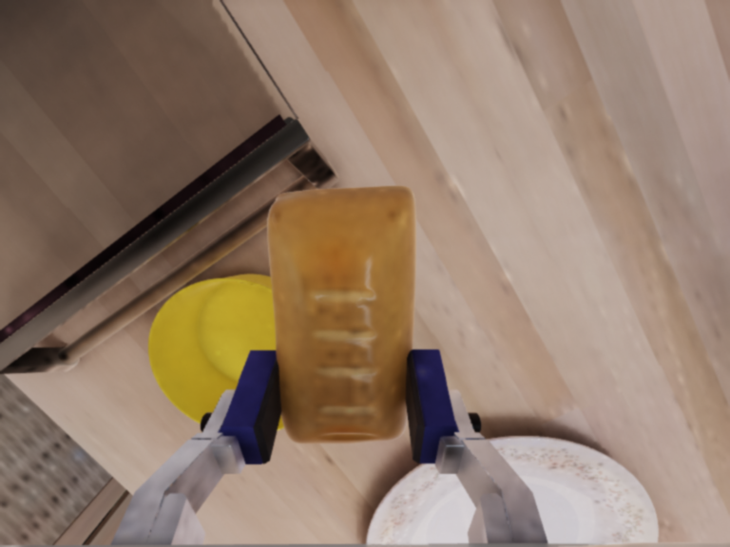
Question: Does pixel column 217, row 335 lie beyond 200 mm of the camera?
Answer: Yes.

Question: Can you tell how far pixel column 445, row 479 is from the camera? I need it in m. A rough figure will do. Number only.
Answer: 0.28

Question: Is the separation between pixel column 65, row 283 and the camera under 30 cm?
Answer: Yes.

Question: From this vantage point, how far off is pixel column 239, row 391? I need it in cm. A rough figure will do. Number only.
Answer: 11

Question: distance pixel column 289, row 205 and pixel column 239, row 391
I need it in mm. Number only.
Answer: 64

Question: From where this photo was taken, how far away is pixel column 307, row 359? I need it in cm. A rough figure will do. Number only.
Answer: 11

